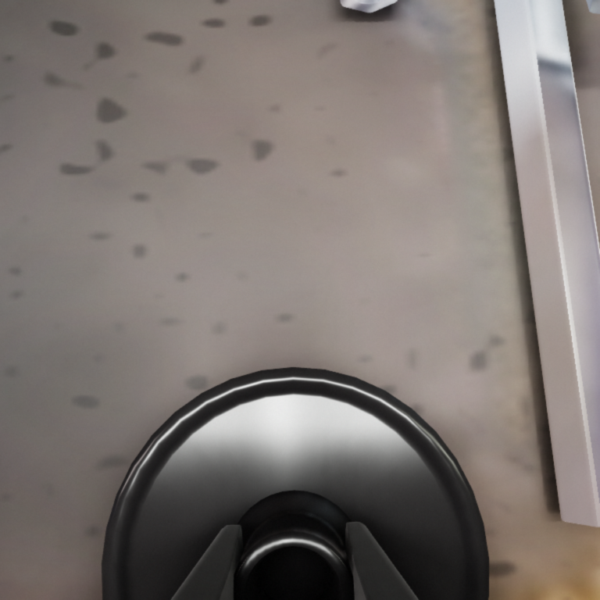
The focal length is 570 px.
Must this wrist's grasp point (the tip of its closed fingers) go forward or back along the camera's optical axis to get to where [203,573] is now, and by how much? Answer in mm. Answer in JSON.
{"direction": "back", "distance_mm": 22}

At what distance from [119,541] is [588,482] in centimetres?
10.2

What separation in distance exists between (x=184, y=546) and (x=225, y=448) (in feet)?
0.066

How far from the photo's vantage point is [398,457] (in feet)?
0.377

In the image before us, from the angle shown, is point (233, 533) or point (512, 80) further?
point (512, 80)

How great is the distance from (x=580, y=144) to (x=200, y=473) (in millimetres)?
119

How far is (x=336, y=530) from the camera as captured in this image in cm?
10.9

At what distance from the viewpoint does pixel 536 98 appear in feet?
0.474

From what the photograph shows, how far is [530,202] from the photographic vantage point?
14.5cm

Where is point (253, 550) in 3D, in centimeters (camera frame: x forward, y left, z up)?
(9.0, 0.7, -4.0)

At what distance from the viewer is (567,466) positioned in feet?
0.437

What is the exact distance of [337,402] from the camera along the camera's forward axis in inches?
4.62

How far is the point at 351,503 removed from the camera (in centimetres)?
11.3

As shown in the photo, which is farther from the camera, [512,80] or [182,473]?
[512,80]

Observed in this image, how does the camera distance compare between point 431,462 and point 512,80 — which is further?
point 512,80

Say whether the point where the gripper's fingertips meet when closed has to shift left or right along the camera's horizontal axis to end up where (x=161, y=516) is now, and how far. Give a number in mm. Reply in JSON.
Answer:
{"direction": "left", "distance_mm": 26}

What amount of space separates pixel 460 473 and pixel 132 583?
0.223ft

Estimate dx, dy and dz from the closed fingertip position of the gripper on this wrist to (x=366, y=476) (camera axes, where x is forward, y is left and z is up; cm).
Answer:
(0.8, -1.4, 1.1)

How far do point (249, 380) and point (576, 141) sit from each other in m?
0.100

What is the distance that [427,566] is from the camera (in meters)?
0.111

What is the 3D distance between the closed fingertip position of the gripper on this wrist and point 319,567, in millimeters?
8

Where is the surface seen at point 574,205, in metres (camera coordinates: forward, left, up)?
(0.139, -0.067, 0.023)

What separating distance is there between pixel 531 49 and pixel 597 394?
88 mm

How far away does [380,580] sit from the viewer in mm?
81

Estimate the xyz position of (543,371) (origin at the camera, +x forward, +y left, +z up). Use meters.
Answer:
(0.140, -0.060, -0.018)
